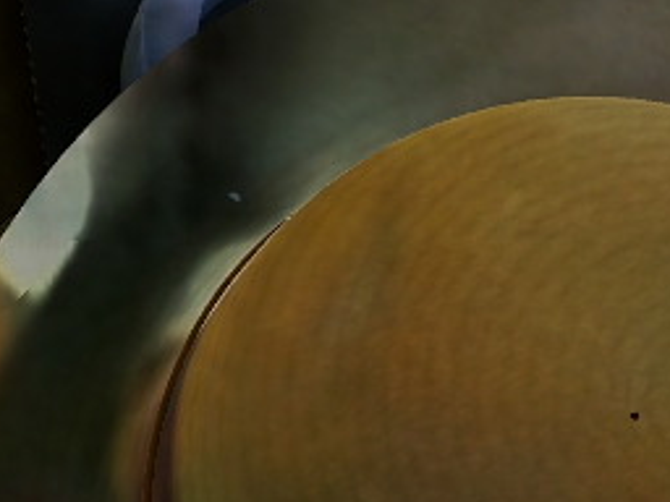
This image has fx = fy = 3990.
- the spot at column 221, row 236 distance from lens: 95.5 centimetres
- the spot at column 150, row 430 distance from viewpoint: 90.8 centimetres
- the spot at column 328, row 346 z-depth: 85.7 centimetres
